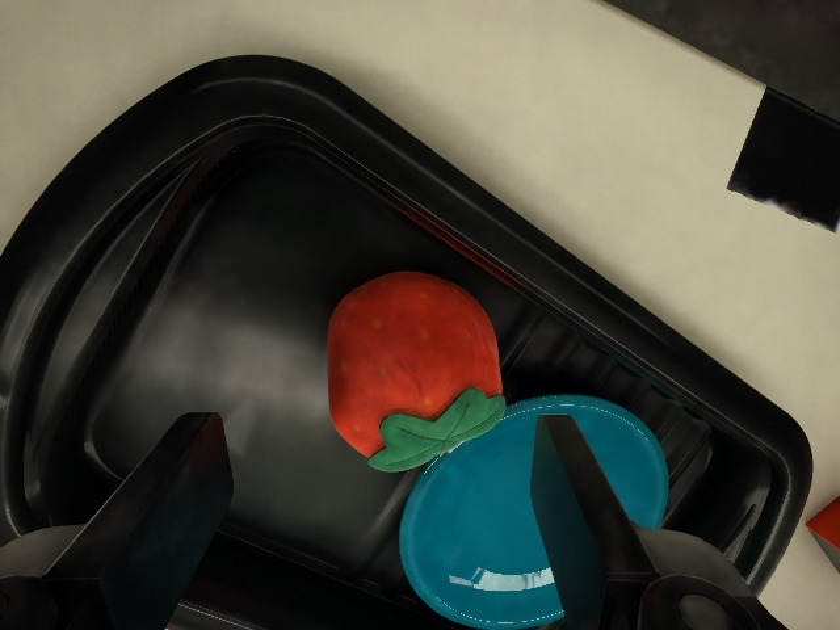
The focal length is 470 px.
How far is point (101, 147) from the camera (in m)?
0.102
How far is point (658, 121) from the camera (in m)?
0.152
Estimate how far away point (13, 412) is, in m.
0.111
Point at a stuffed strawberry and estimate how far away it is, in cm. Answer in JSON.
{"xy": [402, 408], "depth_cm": 11.3}
